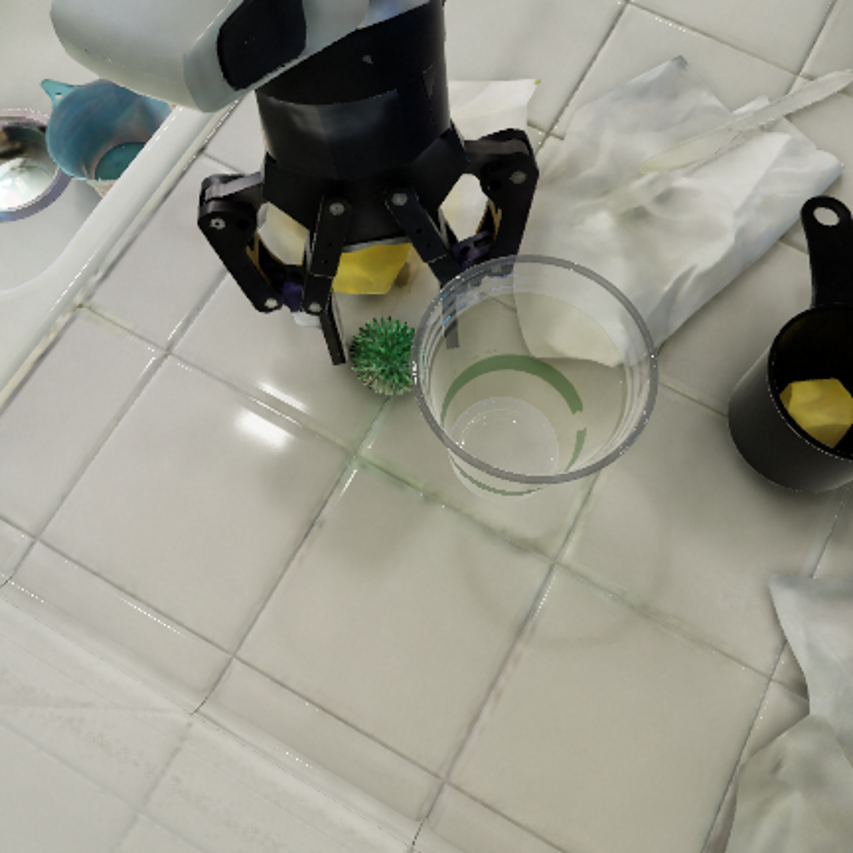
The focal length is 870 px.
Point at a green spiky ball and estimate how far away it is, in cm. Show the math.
Pixel: (387, 370)
Opposite edges: (380, 392), (382, 316)
Span in pixels = sqrt((382 - 380)^2 + (392 - 316)^2) = 76 px
True span: about 3.8 cm
Depth = focal length * true span / span in pixels = 870 * 3.8 / 76 = 43.5 cm
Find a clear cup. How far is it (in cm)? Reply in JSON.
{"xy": [557, 370], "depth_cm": 40.1}
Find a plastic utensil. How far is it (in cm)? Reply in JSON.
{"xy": [703, 145], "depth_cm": 49.0}
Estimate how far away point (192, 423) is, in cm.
43.8
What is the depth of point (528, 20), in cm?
52.6
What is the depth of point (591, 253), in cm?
46.0
